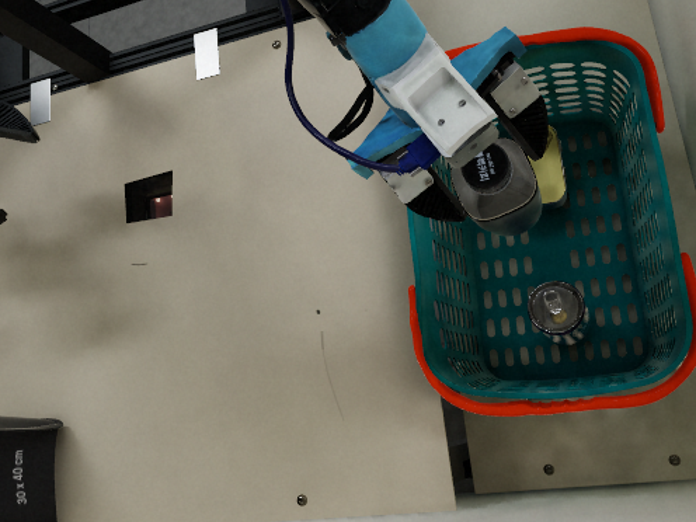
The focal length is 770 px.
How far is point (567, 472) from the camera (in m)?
0.898
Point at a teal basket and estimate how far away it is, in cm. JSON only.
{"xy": [656, 352], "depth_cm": 84.9}
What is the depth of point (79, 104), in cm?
111.4
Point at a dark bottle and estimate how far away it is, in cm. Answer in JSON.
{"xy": [522, 204], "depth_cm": 65.5}
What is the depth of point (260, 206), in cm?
96.5
